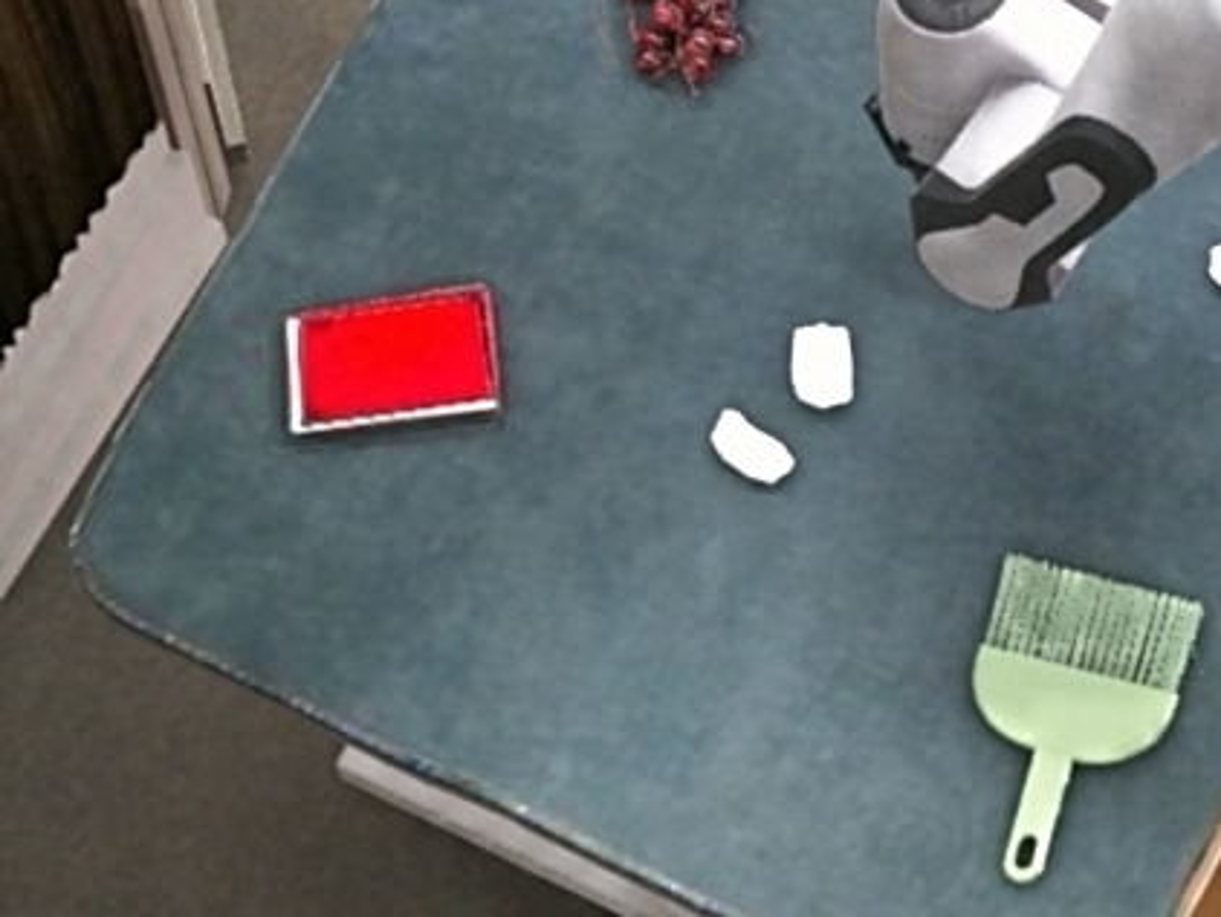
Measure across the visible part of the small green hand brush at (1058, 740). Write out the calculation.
Actual size ≈ 19.6 cm
Edge pixels: (1016, 881), (1108, 579)
Apparent size = sqrt((1108 - 1016)^2 + (881 - 579)^2) = 316 px
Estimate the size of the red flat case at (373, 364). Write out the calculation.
Actual size ≈ 12.8 cm
Edge pixels: (286, 375), (494, 349)
Apparent size = sqrt((494 - 286)^2 + (375 - 349)^2) = 210 px
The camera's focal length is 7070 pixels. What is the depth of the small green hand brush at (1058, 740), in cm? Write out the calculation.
Distance from the camera = focal length * actual size / apparent size = 7070 * 19.6 / 316 = 438.5 cm
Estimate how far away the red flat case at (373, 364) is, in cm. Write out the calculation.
Distance from the camera = focal length * actual size / apparent size = 7070 * 12.8 / 210 = 430.9 cm
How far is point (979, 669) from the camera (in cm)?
425.4
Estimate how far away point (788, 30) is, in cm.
444.9
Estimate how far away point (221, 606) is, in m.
4.295
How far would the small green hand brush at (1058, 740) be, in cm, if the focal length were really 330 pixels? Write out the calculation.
Distance from the camera = focal length * actual size / apparent size = 330 * 19.6 / 316 = 20.5 cm
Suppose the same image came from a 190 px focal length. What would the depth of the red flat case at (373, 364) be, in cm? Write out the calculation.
Distance from the camera = focal length * actual size / apparent size = 190 * 12.8 / 210 = 11.6 cm
